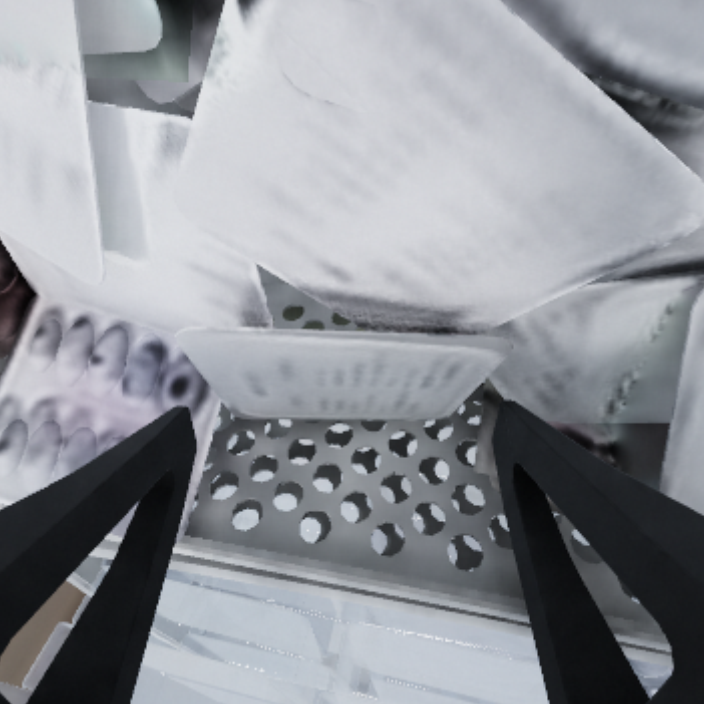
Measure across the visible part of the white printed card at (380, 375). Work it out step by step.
Actual span ≈ 6.4 cm
Opposite edges: (198, 372), (485, 378)
Apparent span = √((485 − 198)² + (378 − 372)²) = 287 px
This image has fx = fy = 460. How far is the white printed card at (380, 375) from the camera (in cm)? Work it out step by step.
Depth = focal length × actual span ÷ apparent span = 460 × 6.4 ÷ 287 = 10.3 cm
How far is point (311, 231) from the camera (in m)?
0.085
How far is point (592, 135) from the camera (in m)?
0.056
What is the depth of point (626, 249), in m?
0.067
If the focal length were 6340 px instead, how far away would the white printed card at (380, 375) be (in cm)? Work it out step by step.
Depth = focal length × actual span ÷ apparent span = 6340 × 6.4 ÷ 287 = 141.4 cm
